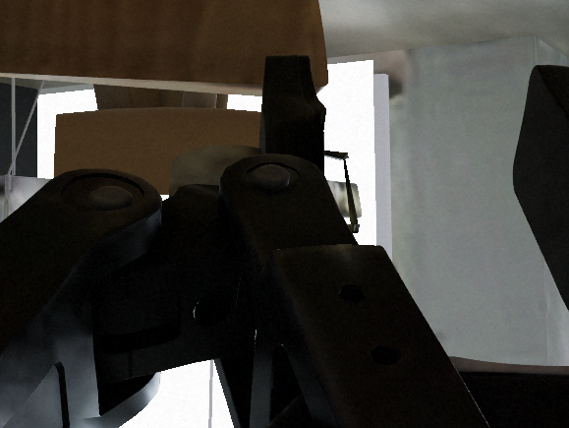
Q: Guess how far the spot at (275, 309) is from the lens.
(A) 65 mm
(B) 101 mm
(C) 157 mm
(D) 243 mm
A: (B) 101 mm
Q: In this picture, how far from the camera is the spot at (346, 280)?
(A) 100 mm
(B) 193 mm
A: (A) 100 mm
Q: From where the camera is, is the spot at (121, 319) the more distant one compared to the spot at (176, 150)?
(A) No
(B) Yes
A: (A) No
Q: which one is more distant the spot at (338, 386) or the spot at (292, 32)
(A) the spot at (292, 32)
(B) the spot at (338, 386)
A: (A) the spot at (292, 32)
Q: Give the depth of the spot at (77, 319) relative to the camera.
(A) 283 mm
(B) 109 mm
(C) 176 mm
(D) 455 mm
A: (B) 109 mm
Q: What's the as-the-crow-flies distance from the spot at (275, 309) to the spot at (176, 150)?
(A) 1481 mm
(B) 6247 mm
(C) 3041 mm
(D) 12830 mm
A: (A) 1481 mm
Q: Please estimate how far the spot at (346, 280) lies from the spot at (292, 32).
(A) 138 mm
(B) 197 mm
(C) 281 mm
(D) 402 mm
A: (D) 402 mm
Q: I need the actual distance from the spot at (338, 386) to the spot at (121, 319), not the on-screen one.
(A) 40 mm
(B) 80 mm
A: (A) 40 mm
